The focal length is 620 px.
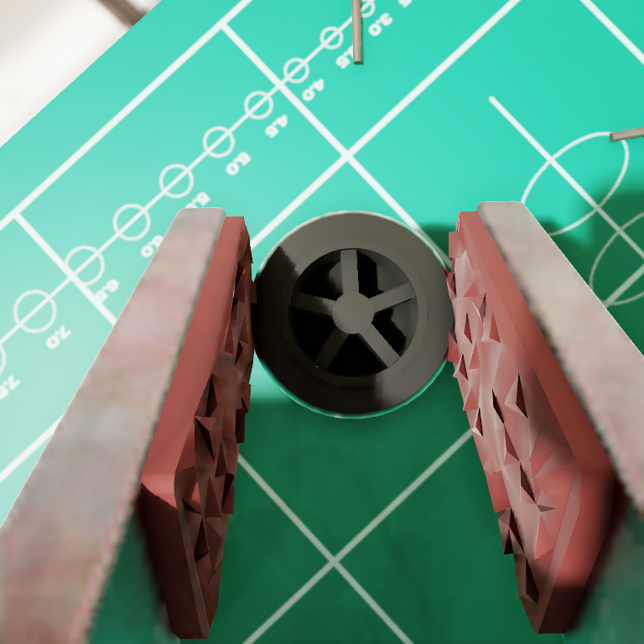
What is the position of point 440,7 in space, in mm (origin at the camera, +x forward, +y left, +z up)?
(112, -21, 56)

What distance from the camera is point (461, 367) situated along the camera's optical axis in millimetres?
66

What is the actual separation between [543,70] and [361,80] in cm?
3.2

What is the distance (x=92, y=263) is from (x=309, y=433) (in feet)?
0.160

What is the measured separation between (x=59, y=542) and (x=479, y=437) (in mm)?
39

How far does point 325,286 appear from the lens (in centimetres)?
7.9

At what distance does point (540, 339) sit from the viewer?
0.156ft

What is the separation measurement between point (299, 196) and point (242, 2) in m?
0.037

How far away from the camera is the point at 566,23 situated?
111 mm

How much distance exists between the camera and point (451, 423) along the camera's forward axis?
10.8cm

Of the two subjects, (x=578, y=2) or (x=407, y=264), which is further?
(x=578, y=2)

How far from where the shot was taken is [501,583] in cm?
10.7

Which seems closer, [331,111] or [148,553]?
[148,553]

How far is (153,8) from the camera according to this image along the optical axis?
0.112m

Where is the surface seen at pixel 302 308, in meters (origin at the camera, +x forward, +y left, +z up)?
(0.072, 0.002, 0.002)

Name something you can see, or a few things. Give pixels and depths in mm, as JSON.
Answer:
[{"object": "thin rod", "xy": [357, 50], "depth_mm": 110}]

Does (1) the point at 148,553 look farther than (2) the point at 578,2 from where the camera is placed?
No

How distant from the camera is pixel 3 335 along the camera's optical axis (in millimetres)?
110
